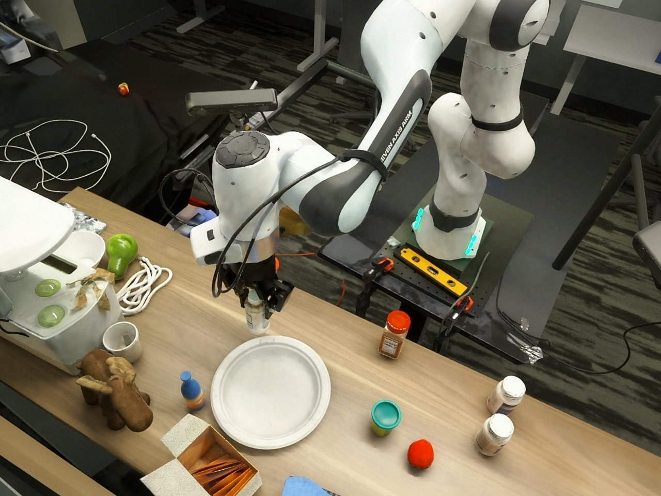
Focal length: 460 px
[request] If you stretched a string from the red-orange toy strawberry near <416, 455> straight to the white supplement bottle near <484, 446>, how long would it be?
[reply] Estimated: 12 centimeters.
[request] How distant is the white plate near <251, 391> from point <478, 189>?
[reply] Around 66 centimeters.
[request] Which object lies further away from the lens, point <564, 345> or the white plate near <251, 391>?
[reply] My answer is point <564, 345>.
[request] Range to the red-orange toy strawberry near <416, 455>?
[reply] That's 77 centimeters.
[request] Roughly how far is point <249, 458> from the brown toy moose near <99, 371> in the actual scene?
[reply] approx 29 centimeters
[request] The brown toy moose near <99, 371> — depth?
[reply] I'd say 75 centimeters.
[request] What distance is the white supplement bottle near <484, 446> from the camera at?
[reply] Roughly 79 centimeters.
